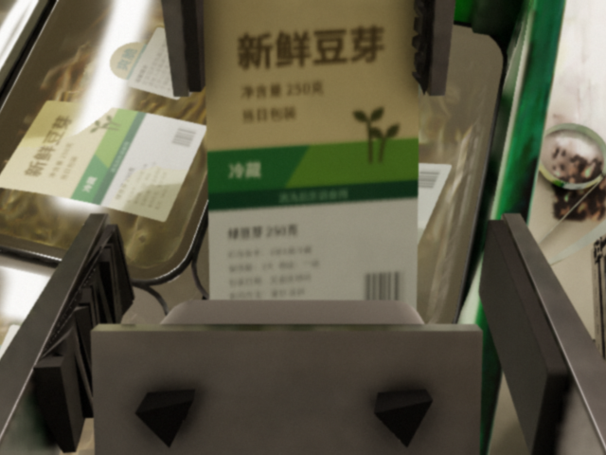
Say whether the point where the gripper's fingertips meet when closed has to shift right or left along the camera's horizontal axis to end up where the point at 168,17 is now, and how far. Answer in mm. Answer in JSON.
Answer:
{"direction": "left", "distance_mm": 33}

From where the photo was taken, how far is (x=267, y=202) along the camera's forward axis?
198 mm

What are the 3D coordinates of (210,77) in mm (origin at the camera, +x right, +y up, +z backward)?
(-24, 39, -195)

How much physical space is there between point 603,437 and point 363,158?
10.8 centimetres

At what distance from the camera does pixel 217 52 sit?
0.195 metres

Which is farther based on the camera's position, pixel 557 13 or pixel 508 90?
pixel 508 90

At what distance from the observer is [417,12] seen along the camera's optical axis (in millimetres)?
191

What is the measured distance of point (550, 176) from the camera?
3.856ft

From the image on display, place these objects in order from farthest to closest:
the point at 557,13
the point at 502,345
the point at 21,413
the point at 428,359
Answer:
the point at 557,13 → the point at 502,345 → the point at 21,413 → the point at 428,359

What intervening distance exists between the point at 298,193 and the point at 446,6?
0.059 metres

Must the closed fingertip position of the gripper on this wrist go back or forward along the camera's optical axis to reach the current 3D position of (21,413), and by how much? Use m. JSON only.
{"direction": "back", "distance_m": 0.051}

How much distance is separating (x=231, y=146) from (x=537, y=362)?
103 mm

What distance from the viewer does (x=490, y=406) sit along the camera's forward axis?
0.239 m

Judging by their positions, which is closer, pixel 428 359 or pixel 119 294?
pixel 428 359

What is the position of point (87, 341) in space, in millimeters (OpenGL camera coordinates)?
(-38, -20, -134)

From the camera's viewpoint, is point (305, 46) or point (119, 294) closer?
point (119, 294)

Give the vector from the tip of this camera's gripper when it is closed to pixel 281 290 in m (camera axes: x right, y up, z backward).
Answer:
(-0.006, -0.011, -0.039)

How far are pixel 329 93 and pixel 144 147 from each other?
0.204 meters

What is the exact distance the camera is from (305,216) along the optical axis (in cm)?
19.9

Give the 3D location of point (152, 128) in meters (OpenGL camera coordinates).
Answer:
(-0.076, 0.050, -0.385)

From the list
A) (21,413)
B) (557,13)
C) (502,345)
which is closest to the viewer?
(21,413)

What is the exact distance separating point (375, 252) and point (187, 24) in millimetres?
75

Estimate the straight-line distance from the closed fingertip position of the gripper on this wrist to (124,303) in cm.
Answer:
4.0

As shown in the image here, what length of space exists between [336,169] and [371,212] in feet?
0.048

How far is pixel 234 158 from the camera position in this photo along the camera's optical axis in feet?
0.647

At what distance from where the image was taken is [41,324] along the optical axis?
0.413ft

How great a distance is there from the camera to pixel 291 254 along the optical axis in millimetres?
200
